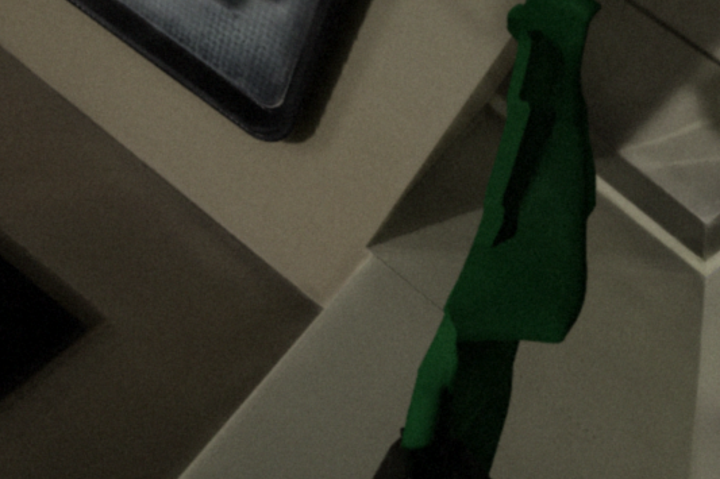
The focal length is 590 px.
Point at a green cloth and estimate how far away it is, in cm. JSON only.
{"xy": [476, 332], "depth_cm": 13.7}
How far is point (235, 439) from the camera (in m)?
0.316
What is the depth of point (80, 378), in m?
0.385
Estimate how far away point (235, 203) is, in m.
0.492
